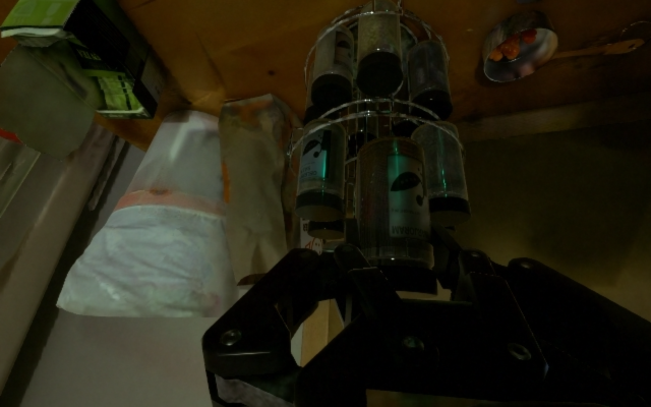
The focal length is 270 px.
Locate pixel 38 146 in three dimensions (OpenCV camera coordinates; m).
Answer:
(-0.312, -0.062, 0.295)

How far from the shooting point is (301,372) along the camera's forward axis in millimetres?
68

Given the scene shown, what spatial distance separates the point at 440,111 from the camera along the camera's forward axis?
0.979 ft

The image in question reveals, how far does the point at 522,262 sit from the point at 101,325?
0.993 meters

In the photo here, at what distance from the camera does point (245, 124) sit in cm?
42.8

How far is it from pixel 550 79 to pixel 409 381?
0.474m

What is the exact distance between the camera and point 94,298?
32.0 centimetres

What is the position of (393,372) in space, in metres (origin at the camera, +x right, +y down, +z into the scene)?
(0.017, 0.042, 0.067)

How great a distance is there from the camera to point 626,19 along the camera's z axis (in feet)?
0.974

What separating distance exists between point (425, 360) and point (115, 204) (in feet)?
3.760

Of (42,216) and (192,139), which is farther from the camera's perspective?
(42,216)

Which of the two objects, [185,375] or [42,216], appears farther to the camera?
[42,216]

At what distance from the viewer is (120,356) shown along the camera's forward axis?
0.687 m

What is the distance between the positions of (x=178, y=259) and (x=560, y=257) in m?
0.503

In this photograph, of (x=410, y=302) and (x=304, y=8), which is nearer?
(x=410, y=302)

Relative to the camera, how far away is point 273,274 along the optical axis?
0.336 ft

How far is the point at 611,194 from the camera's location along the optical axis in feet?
1.173
